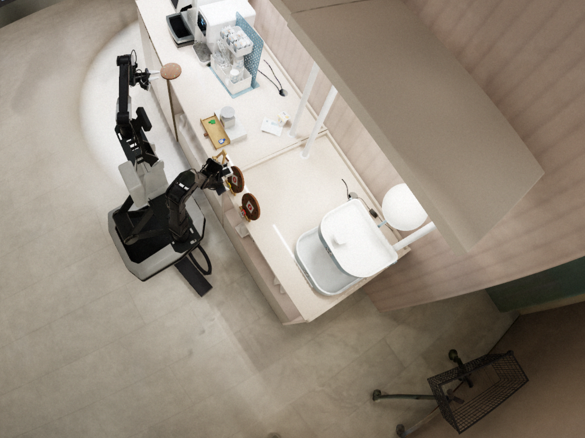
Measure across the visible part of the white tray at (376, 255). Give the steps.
True size ≈ 35.1 cm
Opposite edges: (333, 209), (377, 272)
Size in the image = √((377 − 333)² + (272 − 209)²) = 77 px
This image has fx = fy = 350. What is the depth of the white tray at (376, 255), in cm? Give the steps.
Depth = focal length × true size ÷ size in the image = 350 × 35.1 ÷ 77 = 159.5 cm
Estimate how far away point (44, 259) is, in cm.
189.9
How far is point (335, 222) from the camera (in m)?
1.596
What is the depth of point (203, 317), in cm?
215.4
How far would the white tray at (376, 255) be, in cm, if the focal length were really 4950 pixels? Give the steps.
Depth = focal length × true size ÷ size in the image = 4950 × 35.1 ÷ 77 = 2256.4 cm
